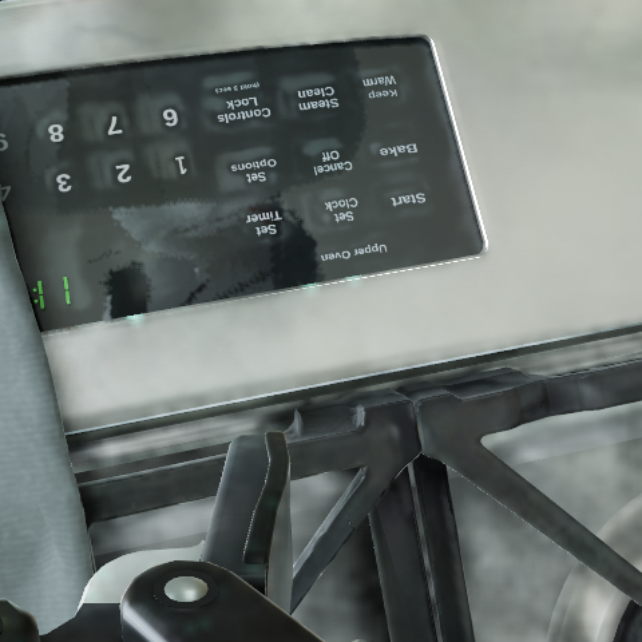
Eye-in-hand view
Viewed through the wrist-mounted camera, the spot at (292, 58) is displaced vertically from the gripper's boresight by 3.1 cm up.
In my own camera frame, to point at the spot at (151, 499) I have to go down.
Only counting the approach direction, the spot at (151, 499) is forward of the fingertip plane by 17.6 cm.
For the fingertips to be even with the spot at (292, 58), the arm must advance 26.9 cm.
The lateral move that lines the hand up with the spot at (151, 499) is 9.1 cm left.
